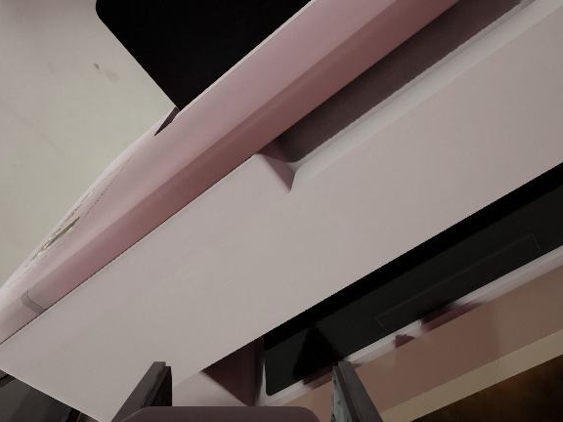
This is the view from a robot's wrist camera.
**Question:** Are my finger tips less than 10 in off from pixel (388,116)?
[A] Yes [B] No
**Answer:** [A] Yes

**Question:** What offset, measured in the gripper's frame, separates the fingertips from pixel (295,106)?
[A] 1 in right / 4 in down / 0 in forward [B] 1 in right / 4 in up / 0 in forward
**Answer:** [B] 1 in right / 4 in up / 0 in forward

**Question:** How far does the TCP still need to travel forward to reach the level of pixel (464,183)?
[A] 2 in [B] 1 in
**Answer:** [B] 1 in

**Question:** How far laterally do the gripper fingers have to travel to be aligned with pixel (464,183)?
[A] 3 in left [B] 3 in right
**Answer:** [B] 3 in right

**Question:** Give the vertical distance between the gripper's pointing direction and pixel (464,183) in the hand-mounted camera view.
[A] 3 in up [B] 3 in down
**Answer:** [A] 3 in up

